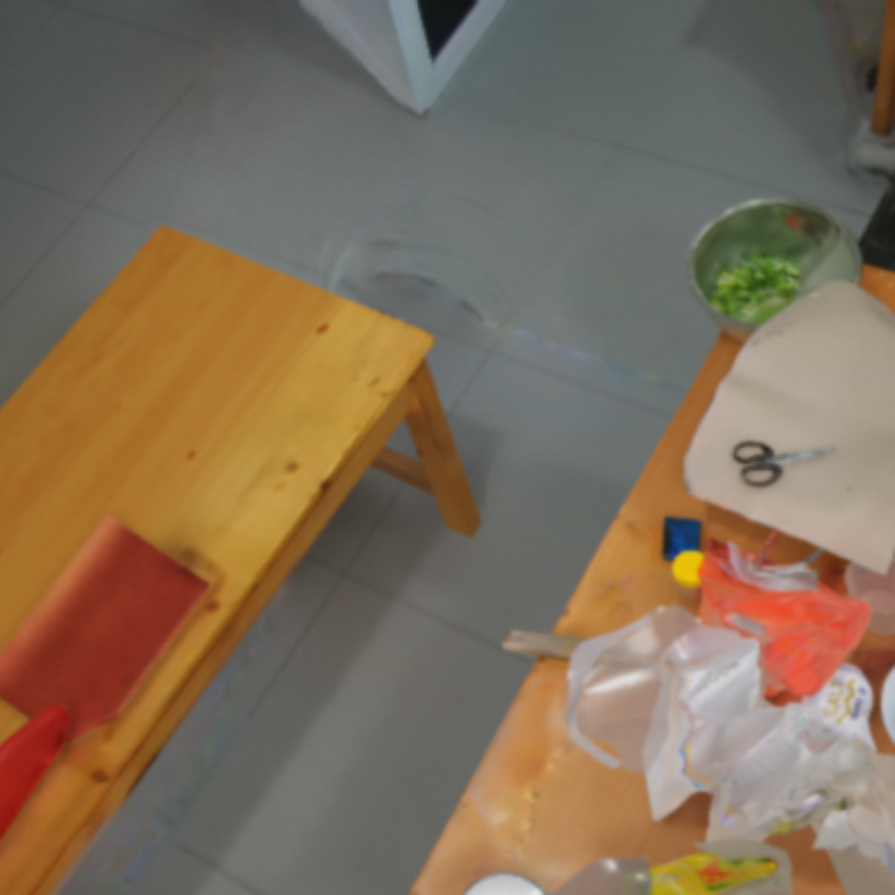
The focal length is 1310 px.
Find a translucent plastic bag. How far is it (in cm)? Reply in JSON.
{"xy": [815, 783], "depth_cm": 131.6}
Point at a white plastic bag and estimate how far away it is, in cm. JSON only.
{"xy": [652, 682], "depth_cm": 149.5}
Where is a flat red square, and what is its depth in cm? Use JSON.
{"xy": [99, 623], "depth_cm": 193.6}
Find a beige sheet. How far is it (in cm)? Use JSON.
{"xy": [877, 427], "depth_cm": 160.4}
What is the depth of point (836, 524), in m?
1.552
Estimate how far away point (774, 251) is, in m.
1.887
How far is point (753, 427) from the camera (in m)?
1.636
